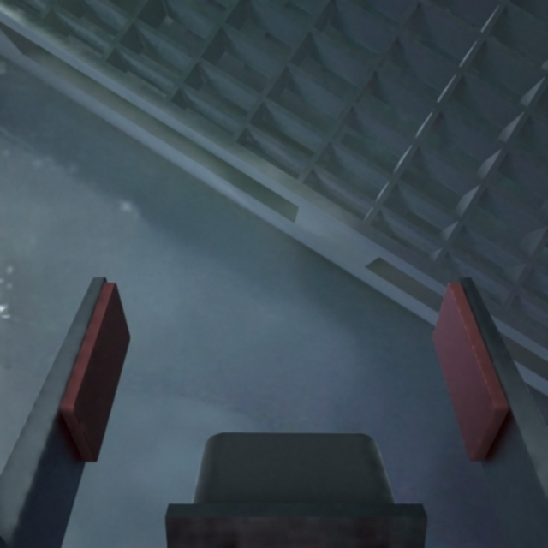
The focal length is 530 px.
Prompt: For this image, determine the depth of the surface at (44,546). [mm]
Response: 108 millimeters.

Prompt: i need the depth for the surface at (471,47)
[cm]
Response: About 40.5 centimeters.

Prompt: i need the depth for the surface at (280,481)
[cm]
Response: Its depth is about 6.2 centimeters.

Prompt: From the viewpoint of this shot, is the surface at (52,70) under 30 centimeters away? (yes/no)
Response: no

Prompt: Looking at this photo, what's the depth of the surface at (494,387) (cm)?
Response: Estimated at 11.9 centimeters.

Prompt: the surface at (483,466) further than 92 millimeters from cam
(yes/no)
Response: yes

